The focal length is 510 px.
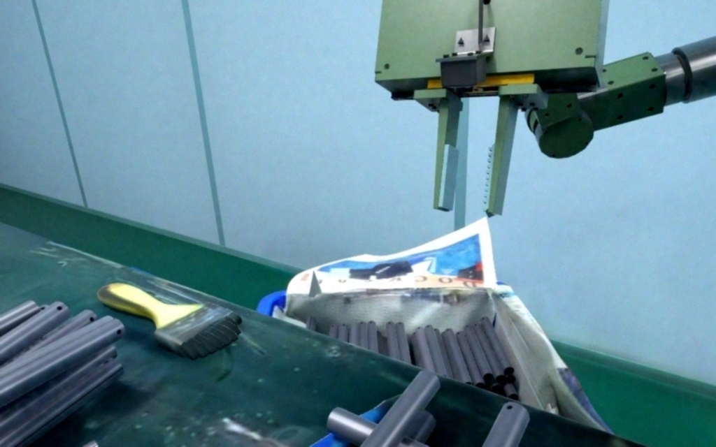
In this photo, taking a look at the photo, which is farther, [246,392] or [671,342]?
[671,342]

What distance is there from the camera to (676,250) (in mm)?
1386

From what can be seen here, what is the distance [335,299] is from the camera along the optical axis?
87.8 centimetres

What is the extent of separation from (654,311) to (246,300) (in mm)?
1456

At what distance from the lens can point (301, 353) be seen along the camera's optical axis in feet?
1.37

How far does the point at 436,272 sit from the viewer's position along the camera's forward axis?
95.1cm

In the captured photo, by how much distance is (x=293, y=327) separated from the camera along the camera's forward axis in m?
0.45

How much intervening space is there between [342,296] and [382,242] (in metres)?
1.08

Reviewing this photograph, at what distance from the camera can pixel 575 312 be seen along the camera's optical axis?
160.9cm

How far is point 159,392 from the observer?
1.249 feet

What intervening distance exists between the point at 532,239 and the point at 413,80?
134.4 cm

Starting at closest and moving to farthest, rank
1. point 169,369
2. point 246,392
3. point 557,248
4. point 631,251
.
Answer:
point 246,392 → point 169,369 → point 631,251 → point 557,248

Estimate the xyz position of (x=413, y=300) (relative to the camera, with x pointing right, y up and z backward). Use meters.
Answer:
(0.097, -0.135, -0.886)

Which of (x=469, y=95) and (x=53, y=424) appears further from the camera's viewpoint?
(x=469, y=95)

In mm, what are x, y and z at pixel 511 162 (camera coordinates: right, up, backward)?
(472, 188, -1564)

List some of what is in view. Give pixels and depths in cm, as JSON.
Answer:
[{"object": "grey cylinder", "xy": [409, 405], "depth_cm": 29.3}, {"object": "brush", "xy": [205, 324], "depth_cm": 43.8}]

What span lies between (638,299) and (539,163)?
492 millimetres

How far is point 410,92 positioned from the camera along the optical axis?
0.40 meters
